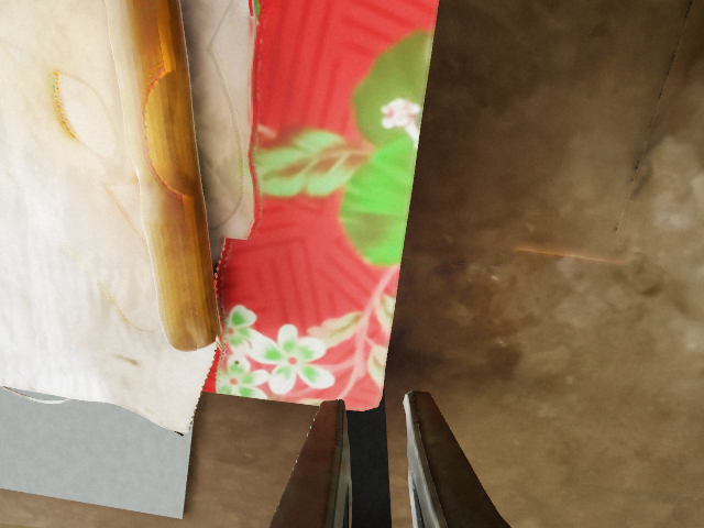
Compared with the spot at pixel <415, 405>, the hammer at <166, 173> is farther from the lens by 0.08 metres.
As the crow flies, the hammer at <166, 173> to the spot at pixel <673, 526> is 0.90 metres.
The spot at pixel <43, 497> sits 0.73 metres from the camera.
